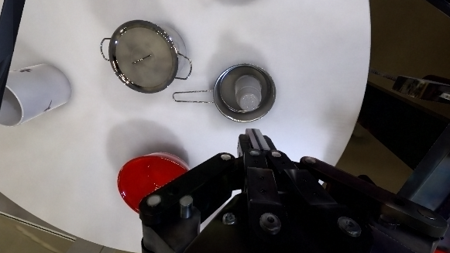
Along the gripper's pointing direction, the silver small pan seen at (227, 93) lies ahead of the fingertips by 0.193 m.
The left/right gap between the gripper fingers and the silver small pan seen at (227, 93) measures 0.007 m to the left.
The grey shaker sits 0.121 m from the gripper's fingertips.
Along the tool axis, point (132, 164) sits beyond the tool tip by 0.183 m.
Relative to the jaws and in their own frame, point (165, 175) is 0.134 m to the left, 0.197 m down and 0.222 m forward.
With respect to the gripper tips, the lateral displacement of point (132, 164) is 0.183 m to the left.
